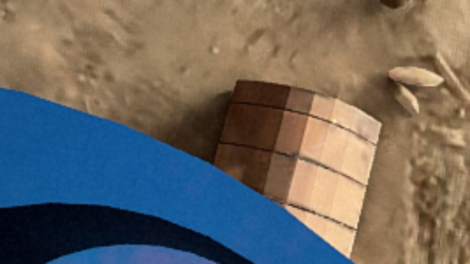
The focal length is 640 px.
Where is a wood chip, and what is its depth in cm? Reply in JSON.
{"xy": [418, 80], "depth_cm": 31.5}
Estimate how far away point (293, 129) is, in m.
0.282
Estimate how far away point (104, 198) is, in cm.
2.6
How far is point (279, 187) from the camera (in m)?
0.277
